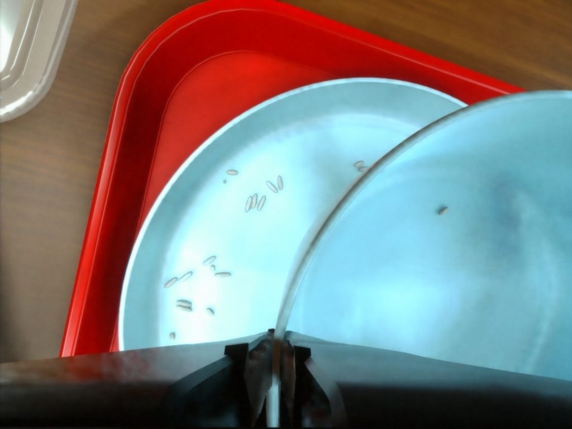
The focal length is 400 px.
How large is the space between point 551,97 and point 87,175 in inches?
5.84

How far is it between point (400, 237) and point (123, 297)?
0.094 meters

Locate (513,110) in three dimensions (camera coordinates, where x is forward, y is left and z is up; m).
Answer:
(0.084, -0.048, 0.022)

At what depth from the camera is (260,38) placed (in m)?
0.151

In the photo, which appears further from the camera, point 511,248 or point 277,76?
point 277,76

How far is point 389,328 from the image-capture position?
0.422 ft

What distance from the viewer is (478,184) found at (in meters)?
0.128

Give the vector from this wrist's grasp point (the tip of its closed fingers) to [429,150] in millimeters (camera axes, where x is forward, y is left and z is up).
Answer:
(15, -41, 52)

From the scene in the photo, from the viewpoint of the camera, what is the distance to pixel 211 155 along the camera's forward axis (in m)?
0.144

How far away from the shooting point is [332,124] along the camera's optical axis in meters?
0.163

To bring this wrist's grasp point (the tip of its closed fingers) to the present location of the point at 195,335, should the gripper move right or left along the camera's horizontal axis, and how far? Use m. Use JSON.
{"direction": "left", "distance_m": 0.035}

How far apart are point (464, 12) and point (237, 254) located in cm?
14.7

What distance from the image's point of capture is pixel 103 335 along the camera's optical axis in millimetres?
153

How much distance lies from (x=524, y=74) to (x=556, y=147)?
10.8cm

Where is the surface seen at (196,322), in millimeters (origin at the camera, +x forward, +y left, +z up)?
(161, 36, -44)

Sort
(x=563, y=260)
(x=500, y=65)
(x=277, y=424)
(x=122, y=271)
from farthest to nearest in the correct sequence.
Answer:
(x=500, y=65)
(x=122, y=271)
(x=563, y=260)
(x=277, y=424)

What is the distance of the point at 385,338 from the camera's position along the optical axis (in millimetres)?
129

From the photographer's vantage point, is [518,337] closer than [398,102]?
Yes

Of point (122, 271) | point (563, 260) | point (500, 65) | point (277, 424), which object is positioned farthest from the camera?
point (500, 65)

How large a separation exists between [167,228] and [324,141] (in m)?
0.071

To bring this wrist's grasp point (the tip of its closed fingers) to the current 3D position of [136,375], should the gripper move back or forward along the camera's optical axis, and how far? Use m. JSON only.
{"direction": "back", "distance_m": 0.069}

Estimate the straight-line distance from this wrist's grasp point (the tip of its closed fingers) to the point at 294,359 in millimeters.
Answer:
59

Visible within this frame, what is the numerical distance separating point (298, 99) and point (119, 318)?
9.8 centimetres

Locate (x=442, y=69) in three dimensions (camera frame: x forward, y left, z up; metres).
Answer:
(0.158, -0.062, 0.057)

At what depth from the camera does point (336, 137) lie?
0.539ft

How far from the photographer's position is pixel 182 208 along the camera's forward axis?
0.151 meters
